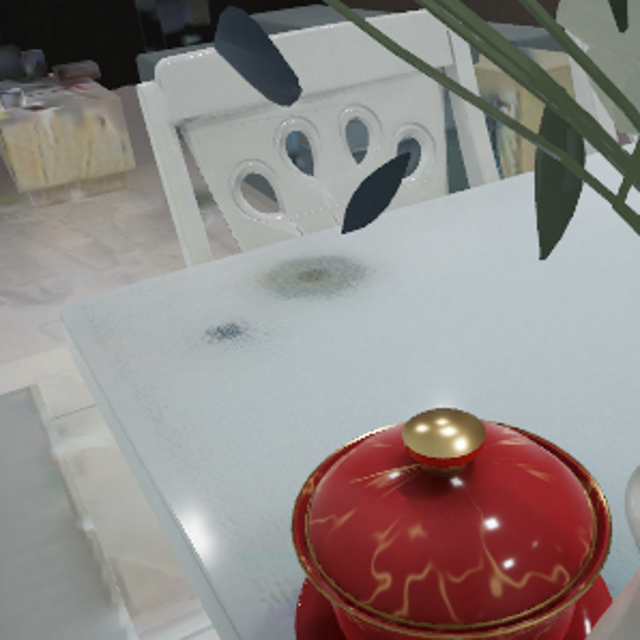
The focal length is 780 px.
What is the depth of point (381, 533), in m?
0.25
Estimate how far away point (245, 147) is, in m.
0.79
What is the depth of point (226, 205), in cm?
78.4
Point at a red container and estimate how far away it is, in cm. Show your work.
Position in the image: (424, 546)
Edges: (330, 467), (572, 588)
Apparent span = sqrt((572 - 330)**2 + (588 - 467)**2) = 271 px
Real span ~ 9.0 cm
Depth = focal length * real span / apparent span = 780 * 9.0 / 271 = 25.9 cm
